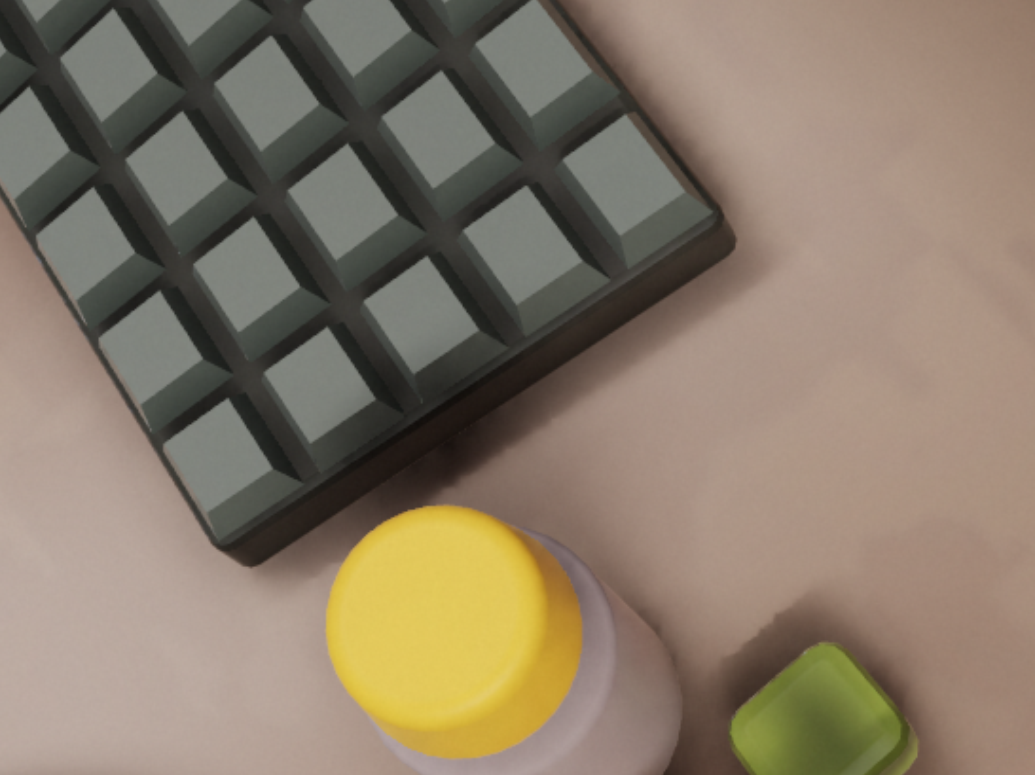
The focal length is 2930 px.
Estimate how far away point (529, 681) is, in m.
0.385
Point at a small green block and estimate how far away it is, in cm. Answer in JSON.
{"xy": [787, 747], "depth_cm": 43.2}
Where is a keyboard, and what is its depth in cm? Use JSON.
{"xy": [414, 107], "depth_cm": 47.0}
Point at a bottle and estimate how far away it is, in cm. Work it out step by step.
Location: (471, 683)
Opposite edges: (406, 765), (596, 575)
Size in pixels = √((596 − 406)² + (765 − 575)²) = 269 px
True size ≈ 3.7 cm
Distance = focal length × true size / size in pixels = 2930 × 3.7 / 269 = 40.3 cm
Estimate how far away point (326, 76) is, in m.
0.483
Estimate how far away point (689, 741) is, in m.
0.454
